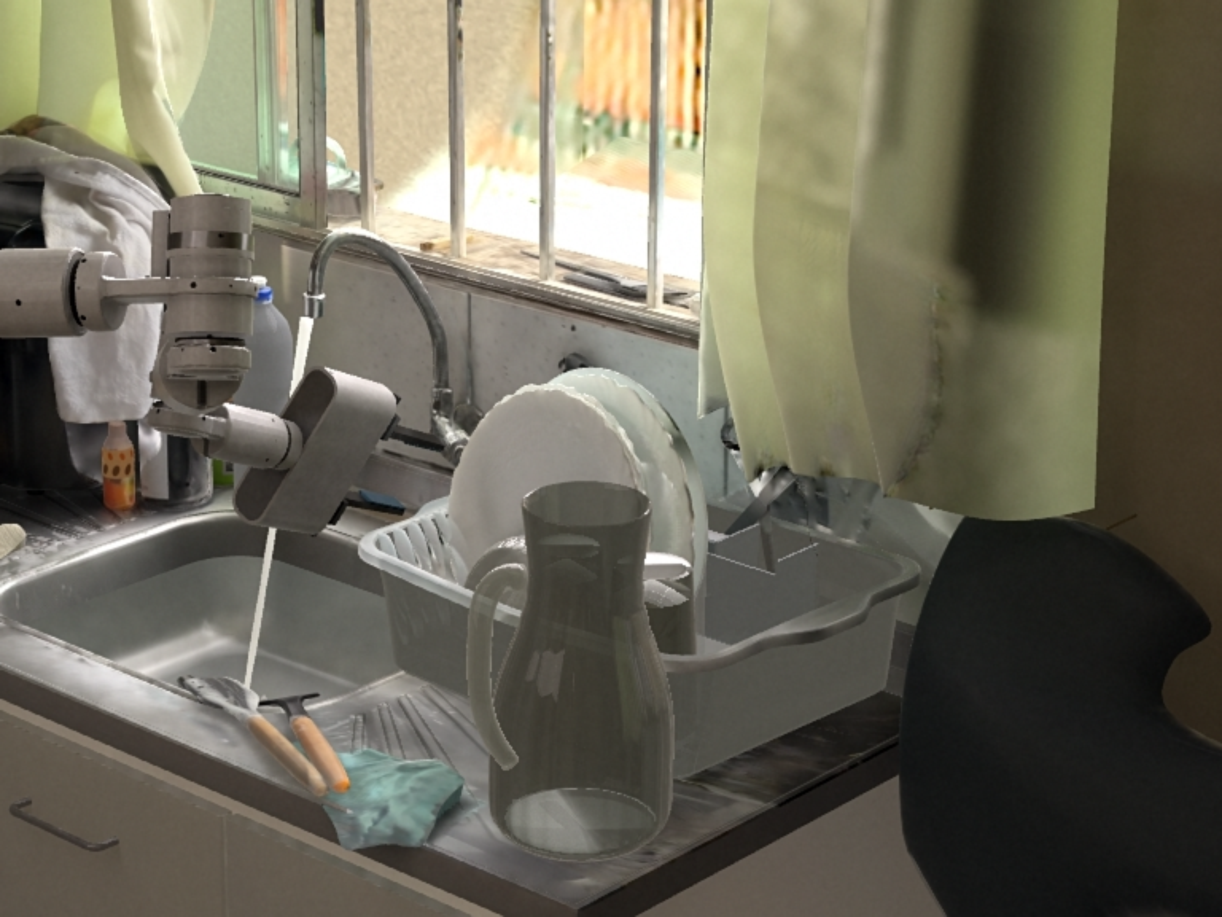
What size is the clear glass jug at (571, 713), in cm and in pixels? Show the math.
Actual span ≈ 29.8 cm
Edges: (548, 485), (587, 860)
Apparent span = √((587 - 548)² + (860 - 485)²) = 377 px
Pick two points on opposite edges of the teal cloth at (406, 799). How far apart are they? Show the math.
Actual span ≈ 10.9 cm
Edges: (327, 799), (459, 799)
Apparent span = 459 - 327 = 132 px
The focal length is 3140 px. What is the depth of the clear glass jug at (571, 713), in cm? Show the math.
Depth = focal length · actual span / apparent span = 3140 · 29.8 / 377 = 248.2 cm
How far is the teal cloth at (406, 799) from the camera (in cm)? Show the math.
Depth = focal length · actual span / apparent span = 3140 · 10.9 / 132 = 259.3 cm
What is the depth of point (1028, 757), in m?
2.580
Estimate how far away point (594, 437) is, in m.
2.780
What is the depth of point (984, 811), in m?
2.609
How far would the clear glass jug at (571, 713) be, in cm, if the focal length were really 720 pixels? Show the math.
Depth = focal length · actual span / apparent span = 720 · 29.8 / 377 = 56.9 cm
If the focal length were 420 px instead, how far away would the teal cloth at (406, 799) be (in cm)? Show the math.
Depth = focal length · actual span / apparent span = 420 · 10.9 / 132 = 34.7 cm
